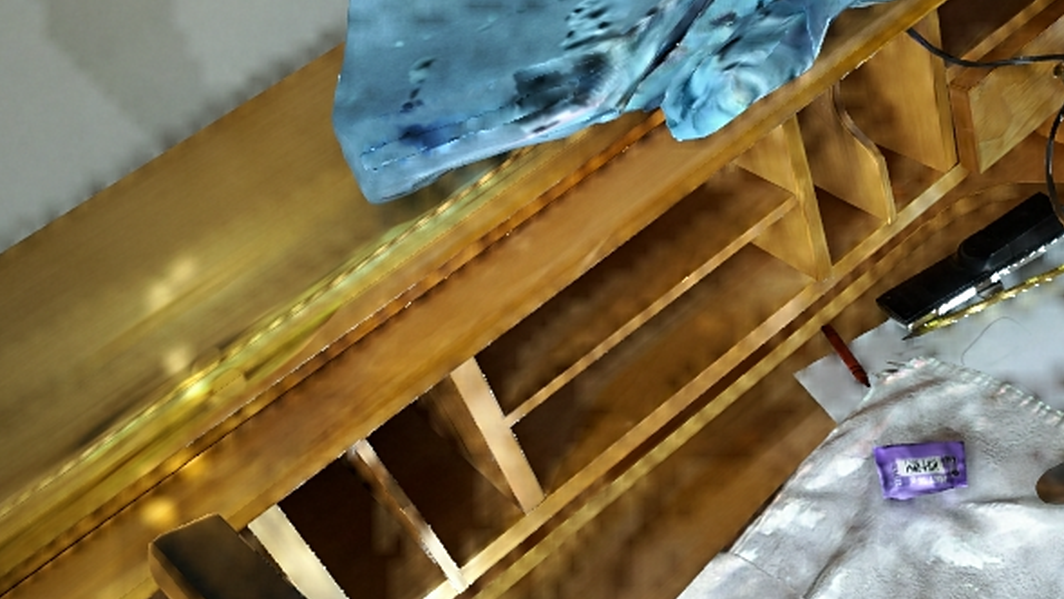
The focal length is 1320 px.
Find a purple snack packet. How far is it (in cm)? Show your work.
Location: (941, 462)
Edges: (879, 474), (966, 462)
Apparent span = √((966 - 879)² + (474 - 462)²) = 88 px
Real span ≈ 6.7 cm
Distance from the camera = focal length × real span / apparent span = 1320 × 6.7 / 88 = 100.5 cm
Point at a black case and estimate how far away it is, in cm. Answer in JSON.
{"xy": [1017, 225], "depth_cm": 115.8}
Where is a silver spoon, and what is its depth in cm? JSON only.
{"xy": [1052, 489], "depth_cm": 96.8}
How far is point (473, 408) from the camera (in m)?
0.82
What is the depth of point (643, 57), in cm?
68.3
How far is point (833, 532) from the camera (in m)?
1.00
